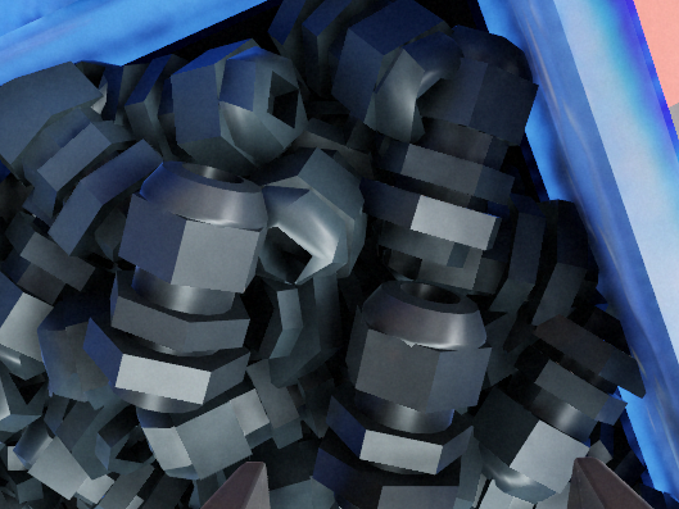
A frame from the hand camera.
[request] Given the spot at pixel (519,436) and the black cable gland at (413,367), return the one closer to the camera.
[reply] The black cable gland at (413,367)
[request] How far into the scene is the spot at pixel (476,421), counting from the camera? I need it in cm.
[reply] 13.4 cm
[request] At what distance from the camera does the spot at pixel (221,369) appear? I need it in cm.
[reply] 11.3 cm
